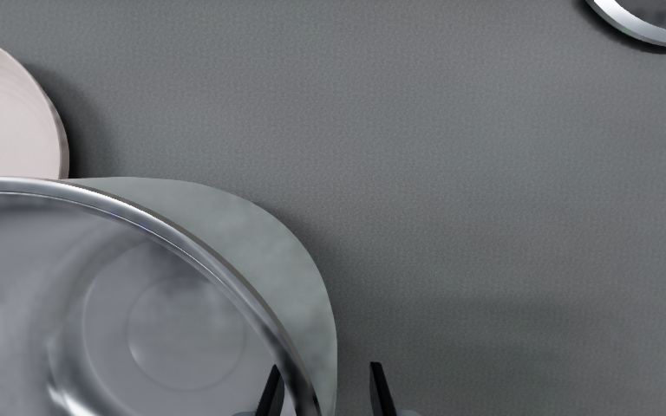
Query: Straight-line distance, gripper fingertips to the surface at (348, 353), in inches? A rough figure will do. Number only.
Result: 4
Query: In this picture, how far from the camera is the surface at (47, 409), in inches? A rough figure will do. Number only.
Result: 7
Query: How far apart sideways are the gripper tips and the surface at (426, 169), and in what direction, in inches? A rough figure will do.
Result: right: 4
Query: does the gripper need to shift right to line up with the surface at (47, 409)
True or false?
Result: False
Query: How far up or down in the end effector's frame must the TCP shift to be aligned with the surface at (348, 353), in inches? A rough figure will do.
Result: down: 2
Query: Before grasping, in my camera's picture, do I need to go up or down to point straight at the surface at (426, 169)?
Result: up
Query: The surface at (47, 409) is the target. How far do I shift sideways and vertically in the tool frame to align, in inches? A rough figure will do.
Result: left: 8, down: 2
